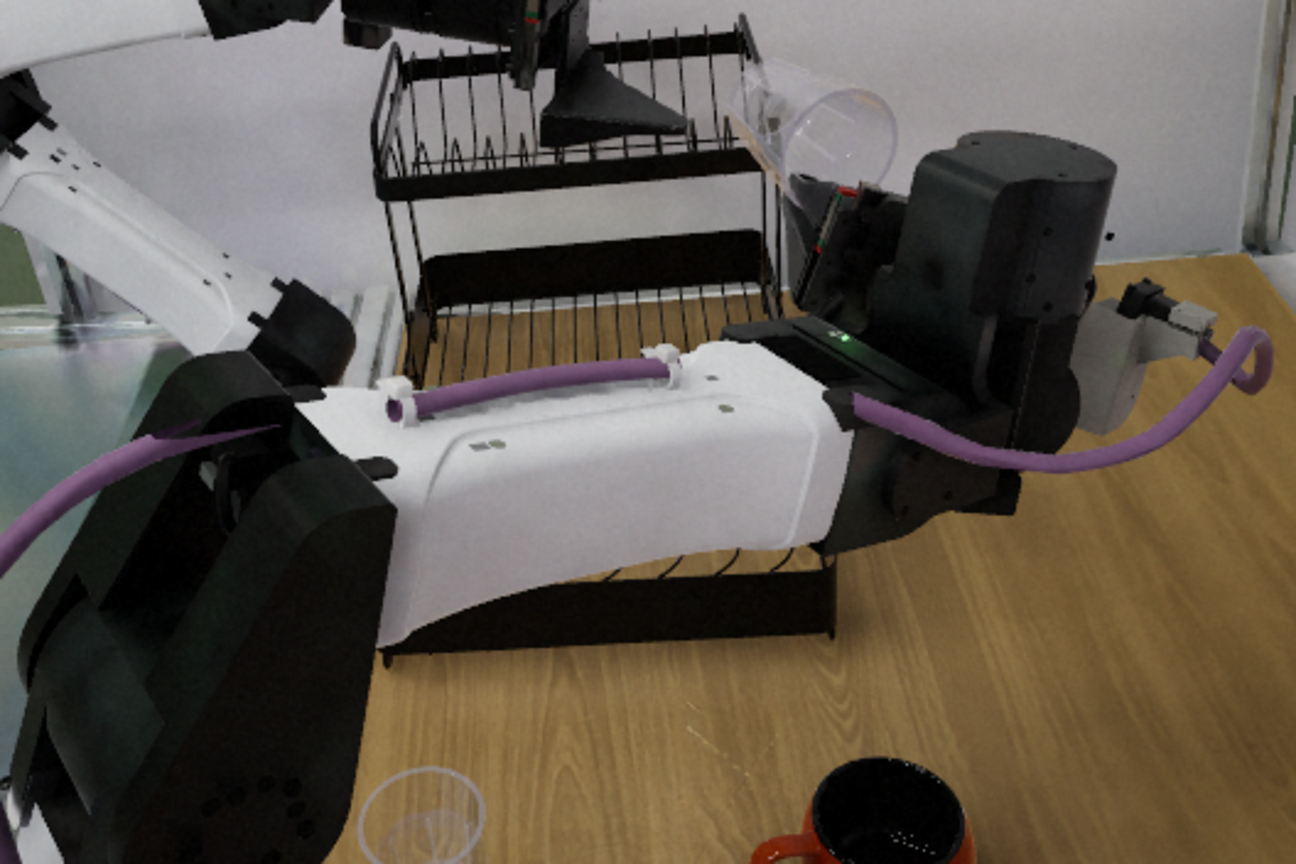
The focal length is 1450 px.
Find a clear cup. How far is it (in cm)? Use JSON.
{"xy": [828, 111], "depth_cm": 74.0}
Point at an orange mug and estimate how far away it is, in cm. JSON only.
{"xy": [894, 835], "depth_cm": 75.0}
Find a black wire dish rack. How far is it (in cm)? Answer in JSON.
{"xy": [575, 261], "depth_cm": 120.5}
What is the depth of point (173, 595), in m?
0.405
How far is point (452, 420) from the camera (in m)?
0.408
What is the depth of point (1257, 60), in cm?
115.0
